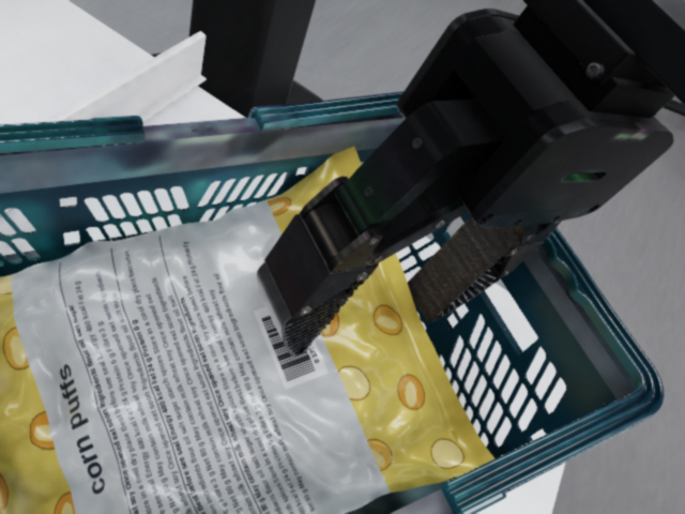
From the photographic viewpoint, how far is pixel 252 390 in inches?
10.26

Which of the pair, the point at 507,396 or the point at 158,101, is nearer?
the point at 507,396

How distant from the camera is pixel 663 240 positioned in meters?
1.888

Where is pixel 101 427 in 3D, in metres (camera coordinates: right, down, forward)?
(-0.101, 0.071, 0.243)

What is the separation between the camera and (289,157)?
1.022ft

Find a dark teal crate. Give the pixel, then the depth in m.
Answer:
[234, 152], 0.289 m

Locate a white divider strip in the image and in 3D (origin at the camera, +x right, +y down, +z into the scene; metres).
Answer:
(173, 76), at (-0.142, -0.152, 0.490)

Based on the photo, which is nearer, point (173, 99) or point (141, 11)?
point (173, 99)

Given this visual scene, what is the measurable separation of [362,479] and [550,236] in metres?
0.150

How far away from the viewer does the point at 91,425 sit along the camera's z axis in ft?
0.798

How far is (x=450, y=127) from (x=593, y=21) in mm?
49

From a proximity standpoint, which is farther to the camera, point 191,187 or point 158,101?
point 158,101

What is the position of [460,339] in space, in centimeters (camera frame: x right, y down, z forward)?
(9.1, 6.4, 44.7)

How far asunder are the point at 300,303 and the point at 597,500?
1295 mm

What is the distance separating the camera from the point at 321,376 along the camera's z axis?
0.272 m

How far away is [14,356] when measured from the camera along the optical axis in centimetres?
25.4

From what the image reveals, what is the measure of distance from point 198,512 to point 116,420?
0.051 m

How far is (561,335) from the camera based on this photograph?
11.51 inches

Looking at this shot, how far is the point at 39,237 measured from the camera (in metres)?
0.280
